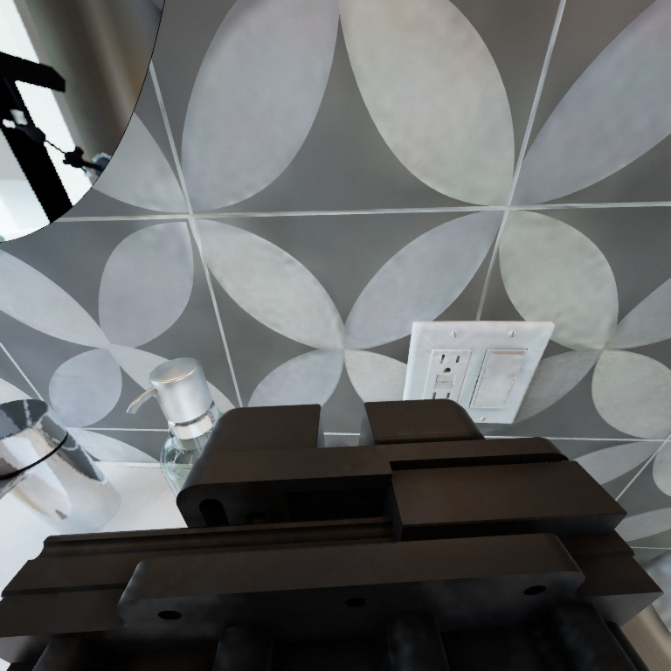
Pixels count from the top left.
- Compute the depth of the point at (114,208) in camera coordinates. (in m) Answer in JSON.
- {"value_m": 0.186}
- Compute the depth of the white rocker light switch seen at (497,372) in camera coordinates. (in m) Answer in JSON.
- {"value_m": 0.225}
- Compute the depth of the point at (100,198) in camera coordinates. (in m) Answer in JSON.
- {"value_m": 0.183}
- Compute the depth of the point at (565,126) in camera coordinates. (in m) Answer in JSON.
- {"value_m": 0.152}
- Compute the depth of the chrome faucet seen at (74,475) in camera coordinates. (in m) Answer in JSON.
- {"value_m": 0.238}
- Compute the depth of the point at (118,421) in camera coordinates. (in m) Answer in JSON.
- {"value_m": 0.294}
